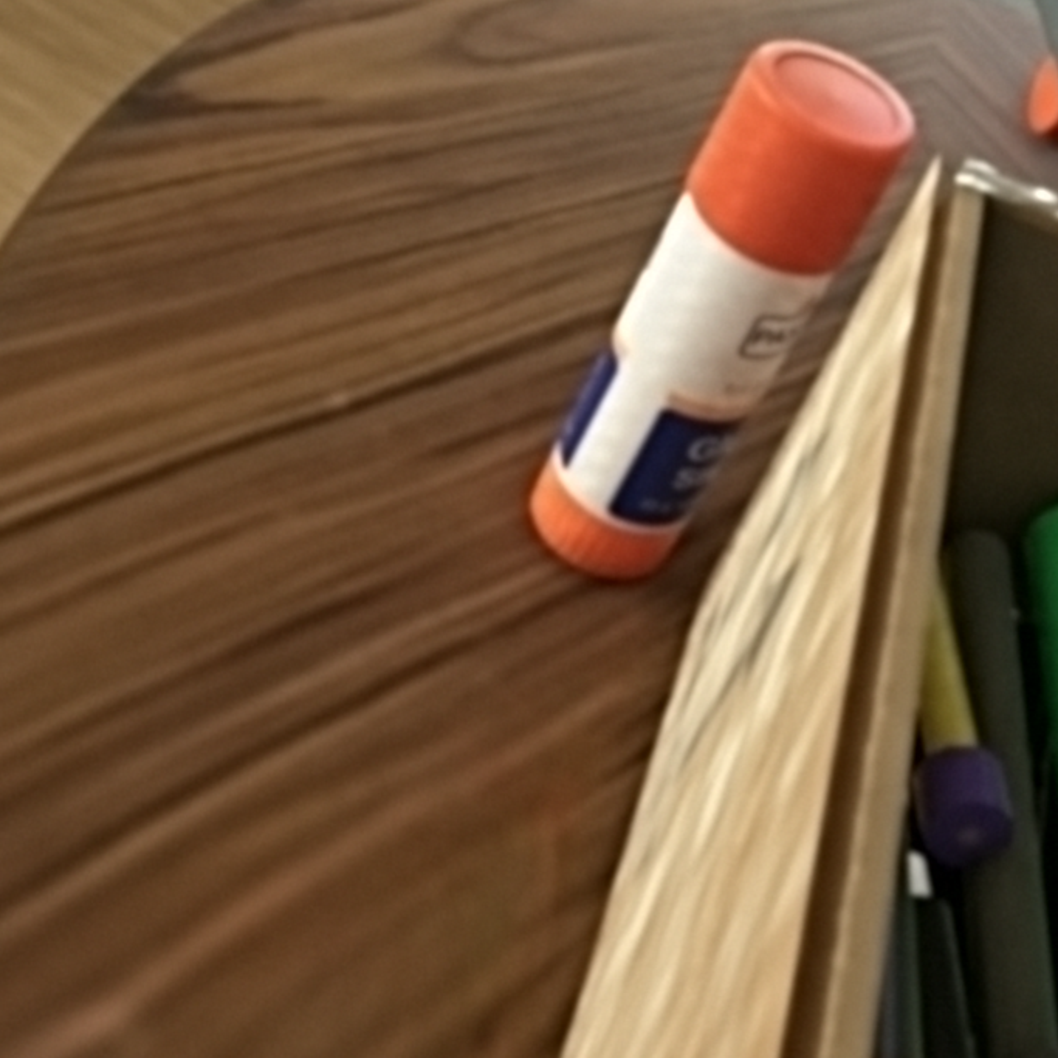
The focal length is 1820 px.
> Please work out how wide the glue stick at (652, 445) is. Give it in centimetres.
Roughly 2.6 cm.
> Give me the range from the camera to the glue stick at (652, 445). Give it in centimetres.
Roughly 29.7 cm.
